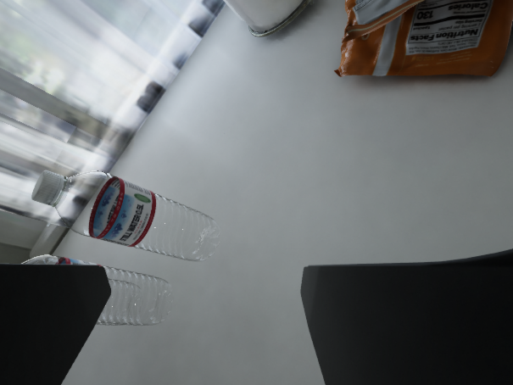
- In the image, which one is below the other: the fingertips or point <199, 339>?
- Point <199, 339> appears below the fingertips in the image.
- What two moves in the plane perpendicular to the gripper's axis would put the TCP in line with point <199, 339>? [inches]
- It's 1.4in left and 9.1in down in the gripper's frame.
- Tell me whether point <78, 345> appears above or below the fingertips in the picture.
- In the picture, point <78, 345> is below the fingertips.
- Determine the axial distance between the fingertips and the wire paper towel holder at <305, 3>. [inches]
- Still 15.8in.
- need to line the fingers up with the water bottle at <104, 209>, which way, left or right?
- Confirmed: left.
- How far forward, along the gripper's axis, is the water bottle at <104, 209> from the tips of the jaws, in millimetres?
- The water bottle at <104, 209> is 153mm ahead.
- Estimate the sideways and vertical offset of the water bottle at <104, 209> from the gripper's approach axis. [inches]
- It's 4.3in left and 2.6in down.
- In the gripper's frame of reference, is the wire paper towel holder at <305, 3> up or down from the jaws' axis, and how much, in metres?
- Go 0.107m up.
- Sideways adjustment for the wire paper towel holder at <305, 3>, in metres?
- Maybe 0.098m right.
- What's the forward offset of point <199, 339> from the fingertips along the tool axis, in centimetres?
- Roughly 14.1cm ahead of the tips.
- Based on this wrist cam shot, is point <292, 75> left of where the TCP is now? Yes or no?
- No.
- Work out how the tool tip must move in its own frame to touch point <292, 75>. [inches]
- Move 3.1in right, 0.9in up and 13.5in forward.
